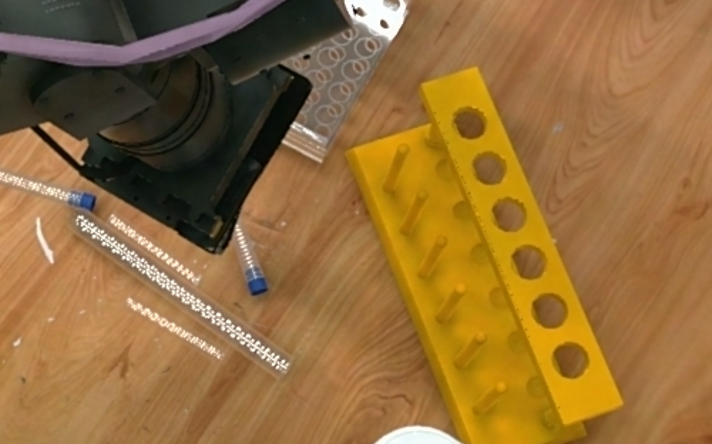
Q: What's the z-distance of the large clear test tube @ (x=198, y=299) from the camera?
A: It's about 84.7 centimetres away.
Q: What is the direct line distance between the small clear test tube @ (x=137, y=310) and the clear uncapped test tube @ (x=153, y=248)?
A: Just about 4.4 centimetres.
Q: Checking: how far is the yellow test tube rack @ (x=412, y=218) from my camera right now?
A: Approximately 85.0 centimetres.
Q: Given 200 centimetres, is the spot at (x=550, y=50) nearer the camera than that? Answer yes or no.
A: Yes
